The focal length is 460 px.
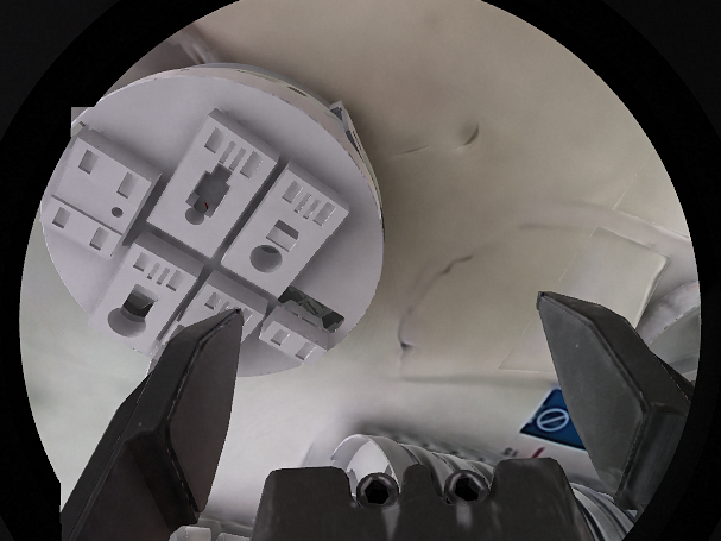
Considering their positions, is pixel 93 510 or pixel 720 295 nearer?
pixel 720 295

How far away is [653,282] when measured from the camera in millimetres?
199

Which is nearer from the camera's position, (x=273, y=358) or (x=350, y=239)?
(x=350, y=239)

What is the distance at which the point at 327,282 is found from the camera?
0.15 meters

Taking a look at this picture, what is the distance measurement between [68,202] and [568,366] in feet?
0.46

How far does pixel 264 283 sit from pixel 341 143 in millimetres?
49

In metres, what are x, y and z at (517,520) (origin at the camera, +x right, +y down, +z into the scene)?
(0.016, 0.026, 0.049)

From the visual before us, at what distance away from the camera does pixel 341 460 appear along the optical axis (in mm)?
257

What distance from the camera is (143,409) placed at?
8.5cm

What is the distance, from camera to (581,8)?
15 mm

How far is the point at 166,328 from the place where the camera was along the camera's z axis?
6.30 inches

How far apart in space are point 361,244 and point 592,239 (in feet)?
0.35

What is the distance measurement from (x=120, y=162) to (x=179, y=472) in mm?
81

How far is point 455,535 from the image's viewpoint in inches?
1.88

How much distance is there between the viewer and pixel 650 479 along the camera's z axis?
0.288 feet

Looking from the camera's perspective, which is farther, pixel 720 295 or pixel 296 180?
pixel 296 180

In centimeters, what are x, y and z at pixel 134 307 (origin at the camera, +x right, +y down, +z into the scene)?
(-8.4, 1.4, 17.1)
